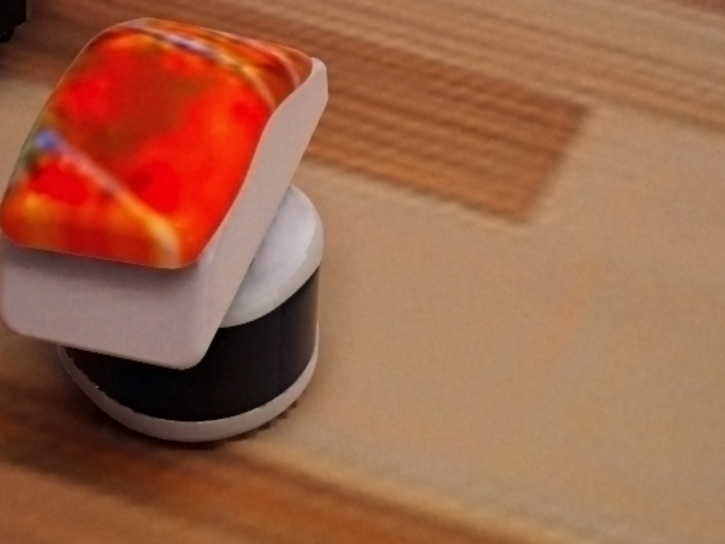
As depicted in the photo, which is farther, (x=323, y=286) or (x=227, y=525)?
(x=323, y=286)

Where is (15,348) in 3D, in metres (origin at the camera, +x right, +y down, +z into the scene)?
(-0.051, 0.011, 0.522)

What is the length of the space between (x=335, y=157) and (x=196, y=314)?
0.08m

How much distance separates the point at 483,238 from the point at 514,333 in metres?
0.02

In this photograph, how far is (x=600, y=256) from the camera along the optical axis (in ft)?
1.77

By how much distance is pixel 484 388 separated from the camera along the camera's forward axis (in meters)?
0.52

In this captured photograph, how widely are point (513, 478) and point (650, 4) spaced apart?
110 millimetres

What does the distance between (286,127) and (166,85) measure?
0.02 meters

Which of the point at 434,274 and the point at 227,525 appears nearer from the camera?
the point at 227,525

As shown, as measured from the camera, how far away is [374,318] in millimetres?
528

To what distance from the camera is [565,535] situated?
0.50 meters

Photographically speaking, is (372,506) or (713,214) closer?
(372,506)

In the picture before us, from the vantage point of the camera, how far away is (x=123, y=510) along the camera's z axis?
49.9 centimetres

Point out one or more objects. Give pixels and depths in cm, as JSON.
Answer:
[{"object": "orange salmon sushi", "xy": [167, 221], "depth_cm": 46.9}]

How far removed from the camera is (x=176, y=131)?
477 millimetres

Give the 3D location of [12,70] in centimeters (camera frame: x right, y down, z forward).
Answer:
(-5.5, -3.2, 56.8)

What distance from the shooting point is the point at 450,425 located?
1.681 ft

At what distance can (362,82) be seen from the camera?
0.57 m
